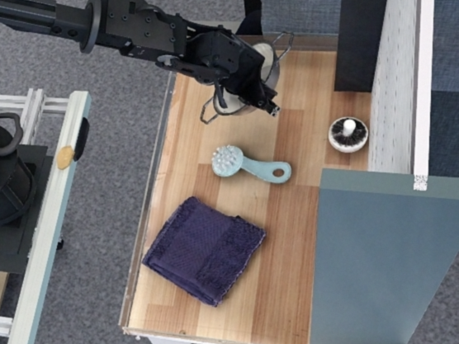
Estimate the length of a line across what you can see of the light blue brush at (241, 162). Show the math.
Real size ~ 9.6 cm
Opposite edges: (211, 159), (291, 169)
Apparent size = sqrt((291 - 211)**2 + (169 - 159)**2) = 81 px
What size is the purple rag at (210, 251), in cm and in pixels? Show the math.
Real size ~ 11.2 cm
Opposite edges: (165, 222), (242, 272)
Apparent size = sqrt((242 - 165)**2 + (272 - 222)**2) = 92 px
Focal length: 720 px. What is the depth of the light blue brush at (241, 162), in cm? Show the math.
Distance from the camera = focal length * real size / apparent size = 720 * 9.6 / 81 = 85.3 cm
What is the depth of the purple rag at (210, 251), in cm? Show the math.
Distance from the camera = focal length * real size / apparent size = 720 * 11.2 / 92 = 87.7 cm
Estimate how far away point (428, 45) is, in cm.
43.2
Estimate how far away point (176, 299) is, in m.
0.83
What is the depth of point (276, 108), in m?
0.72
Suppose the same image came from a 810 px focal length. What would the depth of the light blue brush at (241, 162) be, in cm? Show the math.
Distance from the camera = focal length * real size / apparent size = 810 * 9.6 / 81 = 96.0 cm
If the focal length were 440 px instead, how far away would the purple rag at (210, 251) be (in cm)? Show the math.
Distance from the camera = focal length * real size / apparent size = 440 * 11.2 / 92 = 53.6 cm
